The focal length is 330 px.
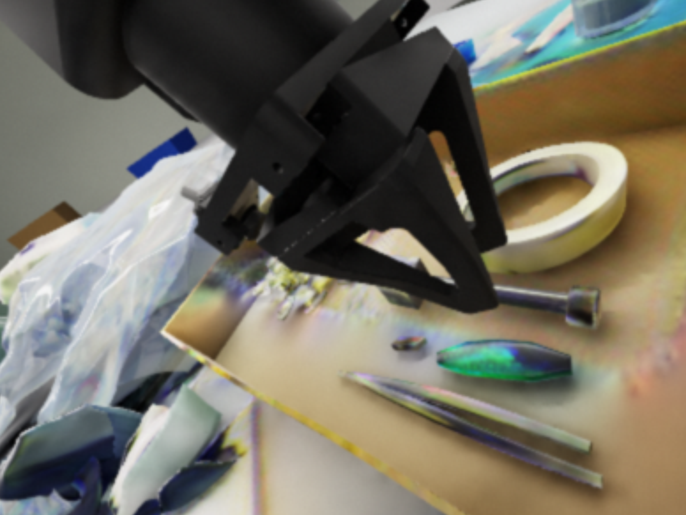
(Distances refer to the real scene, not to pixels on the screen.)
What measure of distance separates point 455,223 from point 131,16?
10.1cm

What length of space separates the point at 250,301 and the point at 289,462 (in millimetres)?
176

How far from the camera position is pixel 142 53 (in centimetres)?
8.9

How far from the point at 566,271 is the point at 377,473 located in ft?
0.51

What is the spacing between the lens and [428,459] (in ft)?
0.56

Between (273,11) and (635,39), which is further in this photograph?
(635,39)

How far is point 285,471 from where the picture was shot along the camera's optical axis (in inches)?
8.29

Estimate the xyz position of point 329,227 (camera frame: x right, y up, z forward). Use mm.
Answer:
(-4, 9, 96)

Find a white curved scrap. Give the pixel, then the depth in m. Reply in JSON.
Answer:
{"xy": [168, 441], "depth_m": 0.237}

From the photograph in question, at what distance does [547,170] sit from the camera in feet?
0.77

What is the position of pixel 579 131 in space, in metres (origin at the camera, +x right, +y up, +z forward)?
(0.169, 0.090, 0.241)

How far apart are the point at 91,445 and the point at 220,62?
32.8 centimetres

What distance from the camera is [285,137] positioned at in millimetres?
63

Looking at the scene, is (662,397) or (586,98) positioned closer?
(662,397)

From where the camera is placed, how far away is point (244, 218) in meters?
0.17

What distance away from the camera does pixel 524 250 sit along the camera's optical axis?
0.619ft

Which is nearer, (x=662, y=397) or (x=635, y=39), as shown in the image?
(x=662, y=397)

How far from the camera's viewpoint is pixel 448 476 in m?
0.16
